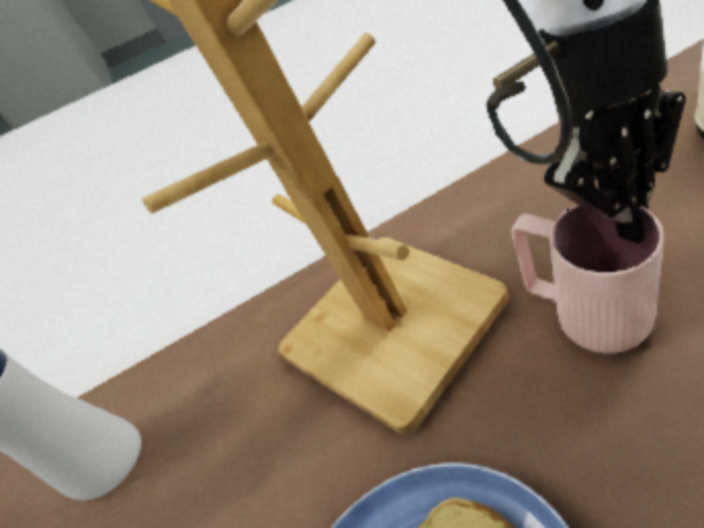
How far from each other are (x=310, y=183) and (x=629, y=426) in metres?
0.289

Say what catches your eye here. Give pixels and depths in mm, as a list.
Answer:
- white bottle (101,447): 511 mm
- wooden mug rack (387,365): 481 mm
- pink mug (608,267): 442 mm

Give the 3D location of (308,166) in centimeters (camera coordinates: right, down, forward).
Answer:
(-2.6, -6.5, 38.2)

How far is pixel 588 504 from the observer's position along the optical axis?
356 millimetres

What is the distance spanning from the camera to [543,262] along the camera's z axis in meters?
0.504

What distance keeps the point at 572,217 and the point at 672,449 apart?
0.598 feet

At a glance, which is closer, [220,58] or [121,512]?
[220,58]

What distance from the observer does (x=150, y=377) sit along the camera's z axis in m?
0.606

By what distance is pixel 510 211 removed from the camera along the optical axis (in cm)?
56.6

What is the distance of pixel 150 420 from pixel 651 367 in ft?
1.478

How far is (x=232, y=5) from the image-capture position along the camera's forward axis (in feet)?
1.027

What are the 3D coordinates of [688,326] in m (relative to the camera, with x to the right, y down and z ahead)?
(0.273, 0.052, 0.404)

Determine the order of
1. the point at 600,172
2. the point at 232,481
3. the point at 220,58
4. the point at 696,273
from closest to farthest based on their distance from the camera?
the point at 220,58 < the point at 600,172 < the point at 696,273 < the point at 232,481

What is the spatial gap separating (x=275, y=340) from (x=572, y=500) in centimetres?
31.8

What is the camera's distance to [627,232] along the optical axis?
1.280ft

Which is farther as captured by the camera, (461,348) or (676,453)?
(461,348)

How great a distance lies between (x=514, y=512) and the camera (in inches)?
14.34

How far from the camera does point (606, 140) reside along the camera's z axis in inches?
13.12
